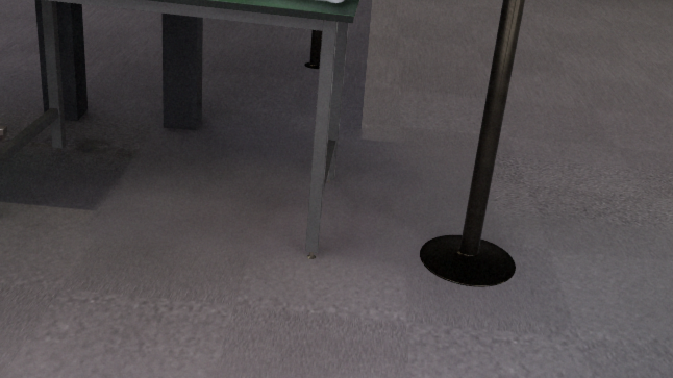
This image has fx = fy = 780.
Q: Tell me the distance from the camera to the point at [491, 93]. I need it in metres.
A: About 2.31 m from the camera.
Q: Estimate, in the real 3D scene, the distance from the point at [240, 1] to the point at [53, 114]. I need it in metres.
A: Roughly 1.16 m in a straight line.
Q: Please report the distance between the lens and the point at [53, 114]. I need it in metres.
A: 2.94 m.
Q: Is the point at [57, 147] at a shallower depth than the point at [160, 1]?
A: no
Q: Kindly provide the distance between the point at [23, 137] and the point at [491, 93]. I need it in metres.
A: It's about 1.59 m.
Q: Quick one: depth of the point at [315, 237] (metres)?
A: The point at [315, 237] sits about 2.48 m away.
